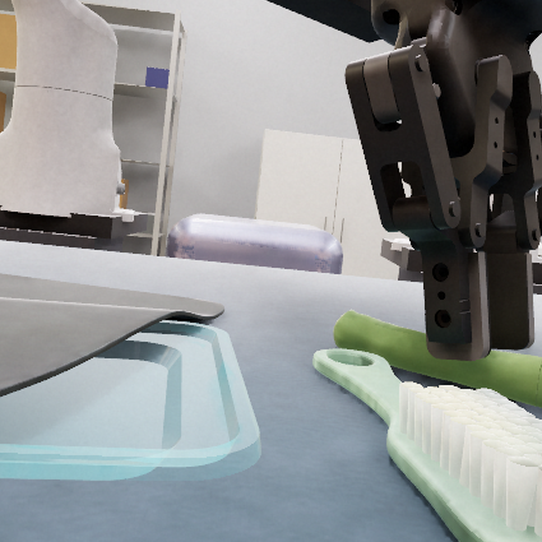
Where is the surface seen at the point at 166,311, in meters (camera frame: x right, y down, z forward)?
(-0.040, 0.016, 0.269)

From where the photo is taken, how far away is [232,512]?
0.456ft

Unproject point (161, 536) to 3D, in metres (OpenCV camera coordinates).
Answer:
(-0.019, 0.047, 0.127)

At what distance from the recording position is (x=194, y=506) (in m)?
0.139

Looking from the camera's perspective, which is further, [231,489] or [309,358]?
[309,358]

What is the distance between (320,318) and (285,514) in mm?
239

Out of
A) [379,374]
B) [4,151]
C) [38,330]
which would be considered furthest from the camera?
[4,151]

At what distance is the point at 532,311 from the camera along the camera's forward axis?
26.8 cm

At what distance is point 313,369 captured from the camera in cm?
26.1

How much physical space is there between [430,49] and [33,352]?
156 mm

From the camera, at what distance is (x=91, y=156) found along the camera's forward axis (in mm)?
781

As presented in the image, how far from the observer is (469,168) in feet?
0.767

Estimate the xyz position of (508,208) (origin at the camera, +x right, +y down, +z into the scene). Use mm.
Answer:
(104, -27, 299)

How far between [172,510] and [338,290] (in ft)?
1.244

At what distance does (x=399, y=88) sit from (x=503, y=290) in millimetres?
103

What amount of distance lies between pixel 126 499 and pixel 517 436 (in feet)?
0.262

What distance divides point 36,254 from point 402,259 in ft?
1.394

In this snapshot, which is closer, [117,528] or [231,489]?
[117,528]

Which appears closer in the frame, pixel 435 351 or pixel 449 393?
pixel 449 393

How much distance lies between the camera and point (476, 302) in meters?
0.237

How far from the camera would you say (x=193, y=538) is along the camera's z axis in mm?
127

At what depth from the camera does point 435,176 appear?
0.214m

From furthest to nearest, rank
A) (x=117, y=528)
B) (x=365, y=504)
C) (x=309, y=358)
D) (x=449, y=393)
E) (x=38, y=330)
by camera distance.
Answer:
(x=309, y=358) → (x=38, y=330) → (x=449, y=393) → (x=365, y=504) → (x=117, y=528)
